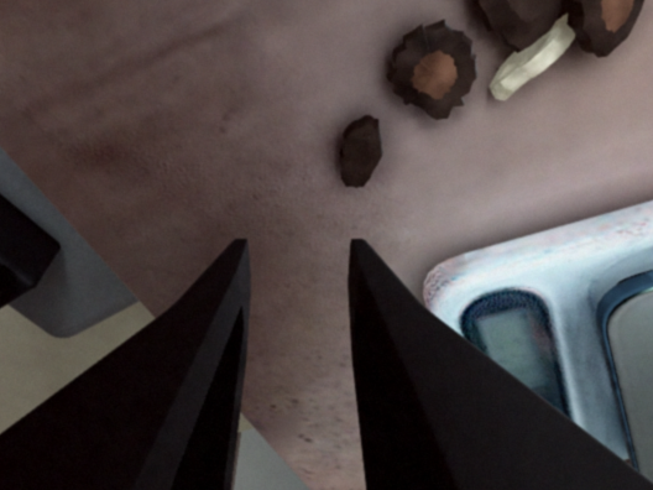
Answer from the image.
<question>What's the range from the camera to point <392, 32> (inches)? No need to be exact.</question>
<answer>The scene depth at point <392, 32> is 5 inches.</answer>
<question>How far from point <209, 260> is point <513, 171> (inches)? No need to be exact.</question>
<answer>The real-world distance between point <513, 171> and point <209, 260> is approximately 4 inches.</answer>
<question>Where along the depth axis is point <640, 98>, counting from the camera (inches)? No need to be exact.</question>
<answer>Point <640, 98> has a depth from the camera of 6 inches.</answer>
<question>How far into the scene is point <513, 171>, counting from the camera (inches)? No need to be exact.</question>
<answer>The distance between the lens and point <513, 171> is 6 inches.</answer>
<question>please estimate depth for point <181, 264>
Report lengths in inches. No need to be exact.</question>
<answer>Point <181, 264> has a depth from the camera of 7 inches.</answer>
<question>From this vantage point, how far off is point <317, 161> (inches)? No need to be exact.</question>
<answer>Point <317, 161> is at a depth of 6 inches.</answer>
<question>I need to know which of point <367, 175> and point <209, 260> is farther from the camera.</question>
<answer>In this photo, of point <367, 175> and point <209, 260>, the more distant one is point <209, 260>.</answer>
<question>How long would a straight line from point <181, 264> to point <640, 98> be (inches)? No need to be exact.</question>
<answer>From point <181, 264> to point <640, 98> it is 6 inches.</answer>
